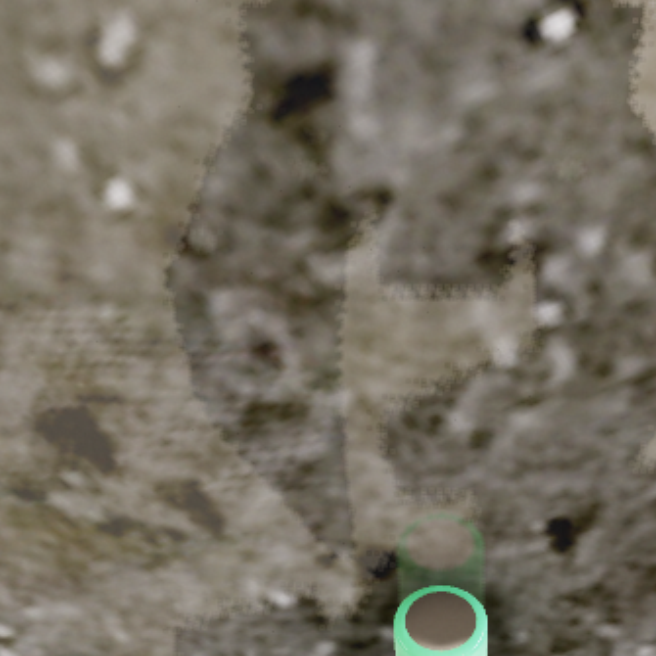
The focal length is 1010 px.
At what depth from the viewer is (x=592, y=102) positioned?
0.078 metres

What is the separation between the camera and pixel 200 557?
11.5cm

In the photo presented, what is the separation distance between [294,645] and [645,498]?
4.7 cm

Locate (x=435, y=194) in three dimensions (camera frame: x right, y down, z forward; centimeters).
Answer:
(0.9, -1.1, 8.5)

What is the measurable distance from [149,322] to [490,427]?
0.113 feet

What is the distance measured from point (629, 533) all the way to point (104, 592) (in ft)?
0.198

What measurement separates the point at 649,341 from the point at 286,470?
0.129 feet

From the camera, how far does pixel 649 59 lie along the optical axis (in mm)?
76

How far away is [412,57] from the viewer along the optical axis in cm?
7.8

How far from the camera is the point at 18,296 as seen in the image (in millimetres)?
95

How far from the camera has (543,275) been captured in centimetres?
8.9

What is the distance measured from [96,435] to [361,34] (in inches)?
1.98

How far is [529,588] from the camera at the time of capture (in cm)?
11.4

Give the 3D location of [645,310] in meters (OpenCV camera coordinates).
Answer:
(0.029, -0.002, 0.090)

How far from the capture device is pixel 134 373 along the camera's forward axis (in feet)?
0.326

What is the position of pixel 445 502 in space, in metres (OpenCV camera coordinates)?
(0.013, 0.019, 0.107)

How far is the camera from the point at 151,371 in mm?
99

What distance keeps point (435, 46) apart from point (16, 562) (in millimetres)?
76
